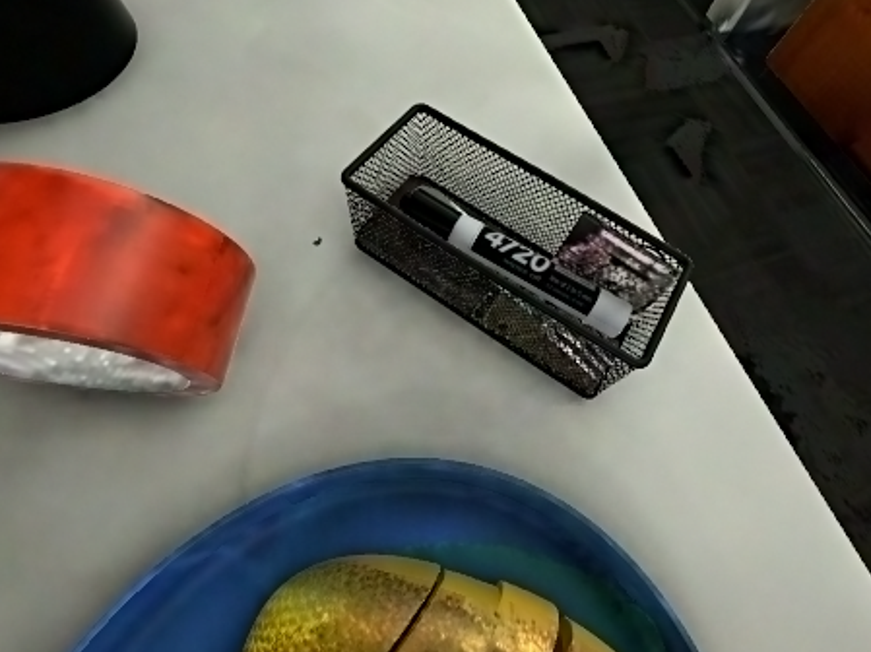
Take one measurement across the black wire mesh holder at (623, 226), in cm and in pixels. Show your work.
True size ≈ 15.1 cm
Edges: (354, 159), (659, 341)
Size in the image = √((659 - 354)² + (341 - 159)²) = 355 px
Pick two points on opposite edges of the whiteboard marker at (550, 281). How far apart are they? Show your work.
True size ≈ 9.2 cm
Edges: (453, 228), (626, 323)
Size in the image = √((626 - 453)² + (323 - 228)²) = 197 px
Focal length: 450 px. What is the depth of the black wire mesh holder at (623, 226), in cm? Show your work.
Depth = focal length × true size / size in the image = 450 × 15.1 / 355 = 19.1 cm
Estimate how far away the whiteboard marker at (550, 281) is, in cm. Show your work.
Depth = focal length × true size / size in the image = 450 × 9.2 / 197 = 21.0 cm
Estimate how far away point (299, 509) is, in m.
0.184
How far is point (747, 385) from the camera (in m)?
0.242
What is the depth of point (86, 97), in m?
0.263
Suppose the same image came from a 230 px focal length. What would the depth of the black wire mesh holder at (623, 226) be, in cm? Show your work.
Depth = focal length × true size / size in the image = 230 × 15.1 / 355 = 9.8 cm
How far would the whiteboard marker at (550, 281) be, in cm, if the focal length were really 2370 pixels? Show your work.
Depth = focal length × true size / size in the image = 2370 × 9.2 / 197 = 110.7 cm
